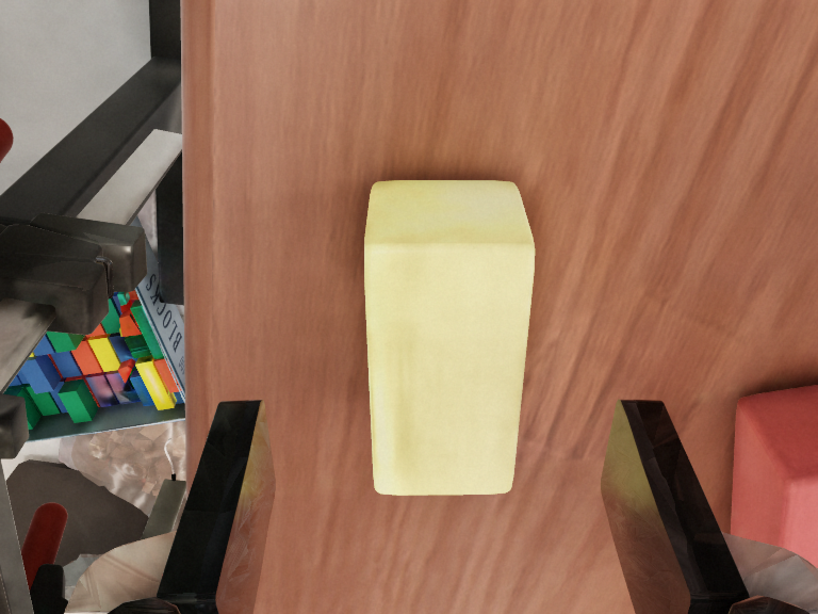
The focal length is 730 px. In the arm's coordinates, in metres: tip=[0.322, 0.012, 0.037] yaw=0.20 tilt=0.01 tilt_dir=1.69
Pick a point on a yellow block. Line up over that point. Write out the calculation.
Yellow block: pixel (470, 367)
Going straight down, the gripper lands at: (435, 381)
Offset right in the picture ~ 0.006 m
Offset up in the picture ~ 0.004 m
Picture right, in the arm's axes = (cos(yaw), sin(yaw)) = (cos(0.20), sin(0.20)) = (0.980, 0.199)
Picture up, in the arm's axes = (-sin(yaw), cos(yaw)) = (-0.199, 0.980)
Move = offset right * picture right + offset up * picture up = 0.006 * (0.980, 0.199) + 0.004 * (-0.199, 0.980) = (0.005, 0.005) m
Target = tip + move = (0.322, 0.012) + (0.005, 0.005) = (0.327, 0.017) m
Length of the move = sqrt(0.005**2 + 0.005**2) = 0.007 m
Already lined up (within 0.02 m)? 0.007 < 0.02, so yes
